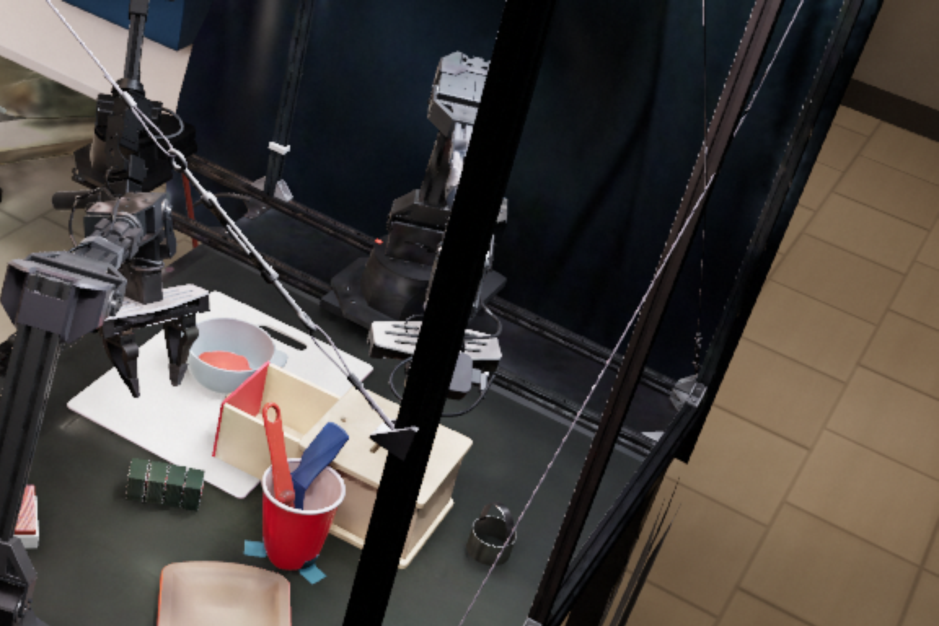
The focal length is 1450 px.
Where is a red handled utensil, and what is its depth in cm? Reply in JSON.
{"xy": [282, 491], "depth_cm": 167.4}
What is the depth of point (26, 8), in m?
2.89
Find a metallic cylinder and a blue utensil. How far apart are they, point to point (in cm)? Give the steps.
Metallic cylinder: pixel (481, 556), depth ≈ 176.3 cm
Blue utensil: pixel (333, 444), depth ≈ 168.4 cm
Offset in the image plane ≈ 23.0 cm
Depth offset = 176.3 − 168.4 = 7.9 cm
Straight-line distance = √(offset in the image plane² + depth offset²) = √(23.0² + 7.9²) = 24.3 cm
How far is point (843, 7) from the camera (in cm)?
174.5
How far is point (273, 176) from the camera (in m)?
2.34
